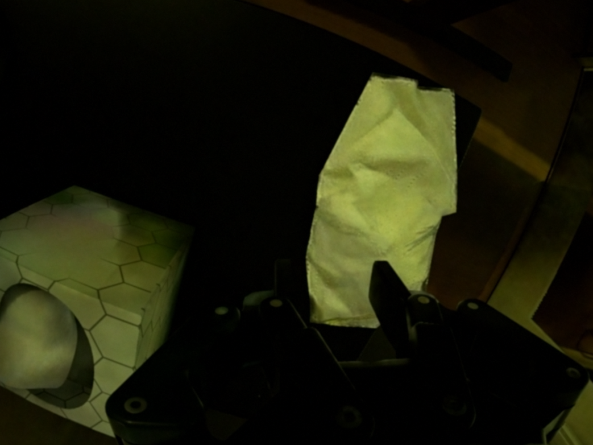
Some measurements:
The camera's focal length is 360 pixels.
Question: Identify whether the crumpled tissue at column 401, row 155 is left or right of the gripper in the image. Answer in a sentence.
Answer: To bring the tool in line with the crumpled tissue at column 401, row 155, nudge it right.

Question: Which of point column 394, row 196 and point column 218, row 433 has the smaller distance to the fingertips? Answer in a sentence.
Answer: Of point column 394, row 196 and point column 218, row 433, the fingers are closer to point column 394, row 196.

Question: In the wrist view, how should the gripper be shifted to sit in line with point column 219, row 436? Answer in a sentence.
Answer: The alignment correction needed for point column 219, row 436 in the gripper's own frame is 101 mm to the left and 330 mm down.

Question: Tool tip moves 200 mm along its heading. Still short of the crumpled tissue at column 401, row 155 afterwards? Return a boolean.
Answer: False

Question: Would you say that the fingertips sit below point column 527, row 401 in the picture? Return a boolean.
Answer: False.

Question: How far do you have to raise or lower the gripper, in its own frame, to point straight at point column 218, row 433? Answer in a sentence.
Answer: For the arm to point straight at point column 218, row 433, its up/down shift in the tool frame is 330 mm down.

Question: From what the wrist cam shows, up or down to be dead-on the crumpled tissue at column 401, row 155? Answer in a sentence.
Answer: To line up on the crumpled tissue at column 401, row 155, the camera view shows the gripper should go up.

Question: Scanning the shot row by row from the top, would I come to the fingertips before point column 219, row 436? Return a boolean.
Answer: True.

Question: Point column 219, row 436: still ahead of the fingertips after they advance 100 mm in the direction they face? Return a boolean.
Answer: True

